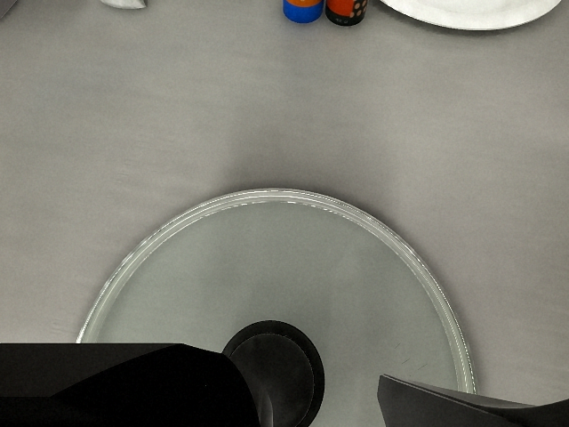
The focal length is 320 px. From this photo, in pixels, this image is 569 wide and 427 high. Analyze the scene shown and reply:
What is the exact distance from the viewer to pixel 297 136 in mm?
270

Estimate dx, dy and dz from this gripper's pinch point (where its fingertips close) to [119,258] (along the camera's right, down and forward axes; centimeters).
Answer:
(-11.9, -3.3, 10.8)

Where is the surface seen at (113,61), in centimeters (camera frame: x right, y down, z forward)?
(-15.9, -14.1, 29.9)

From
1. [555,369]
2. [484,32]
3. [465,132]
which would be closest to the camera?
[555,369]

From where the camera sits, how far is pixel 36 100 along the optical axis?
0.28 m

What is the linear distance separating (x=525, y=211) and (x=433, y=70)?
14.7cm

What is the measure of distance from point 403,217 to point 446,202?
3.7 cm

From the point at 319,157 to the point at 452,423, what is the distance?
0.695 feet

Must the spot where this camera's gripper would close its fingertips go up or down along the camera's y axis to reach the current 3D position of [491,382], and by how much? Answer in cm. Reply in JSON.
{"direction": "down", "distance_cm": 4.1}

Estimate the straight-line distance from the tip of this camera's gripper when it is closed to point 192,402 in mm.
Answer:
121

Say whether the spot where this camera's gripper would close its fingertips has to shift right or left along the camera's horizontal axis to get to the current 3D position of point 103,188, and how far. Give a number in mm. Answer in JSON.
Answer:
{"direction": "left", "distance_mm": 142}

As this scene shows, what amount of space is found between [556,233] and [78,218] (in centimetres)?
35.8

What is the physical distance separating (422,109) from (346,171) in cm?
9.3

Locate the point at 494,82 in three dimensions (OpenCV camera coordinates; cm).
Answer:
(19.0, -11.8, 29.1)

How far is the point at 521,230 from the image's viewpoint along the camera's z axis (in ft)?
0.79

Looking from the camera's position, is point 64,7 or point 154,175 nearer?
point 154,175

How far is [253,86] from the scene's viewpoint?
289 mm

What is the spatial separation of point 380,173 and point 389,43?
14.2cm

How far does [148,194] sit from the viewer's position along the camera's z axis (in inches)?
9.85

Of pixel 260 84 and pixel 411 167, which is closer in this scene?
pixel 411 167

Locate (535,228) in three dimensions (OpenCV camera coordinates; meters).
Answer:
(0.188, 0.011, 0.241)

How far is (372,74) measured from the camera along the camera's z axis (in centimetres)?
29.4

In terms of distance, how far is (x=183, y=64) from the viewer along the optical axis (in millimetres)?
298

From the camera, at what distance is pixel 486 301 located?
222 mm

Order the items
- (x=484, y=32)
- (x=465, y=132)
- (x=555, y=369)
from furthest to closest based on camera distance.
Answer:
(x=484, y=32)
(x=465, y=132)
(x=555, y=369)

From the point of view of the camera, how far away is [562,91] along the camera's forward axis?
0.29m

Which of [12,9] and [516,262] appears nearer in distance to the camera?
[516,262]
